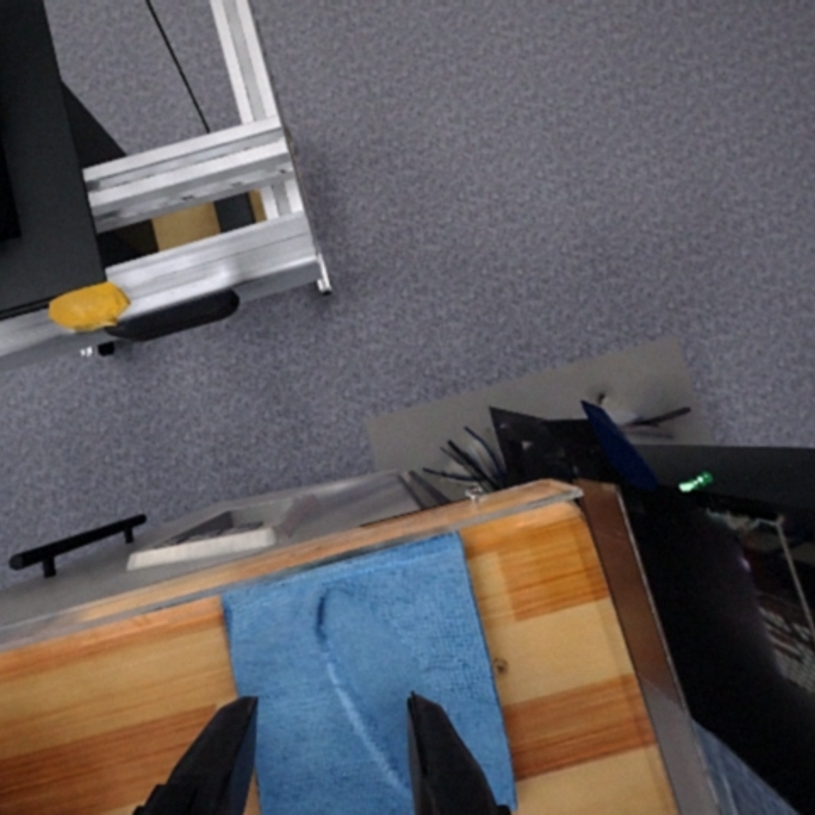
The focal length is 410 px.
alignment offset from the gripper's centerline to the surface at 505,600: Right: 7 centimeters, up: 3 centimeters.
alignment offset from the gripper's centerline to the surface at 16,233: Left: 15 centimeters, up: 19 centimeters.
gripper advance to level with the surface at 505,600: 4 centimeters.
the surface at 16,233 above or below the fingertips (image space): Above.
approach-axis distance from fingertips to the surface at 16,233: 4 centimeters.
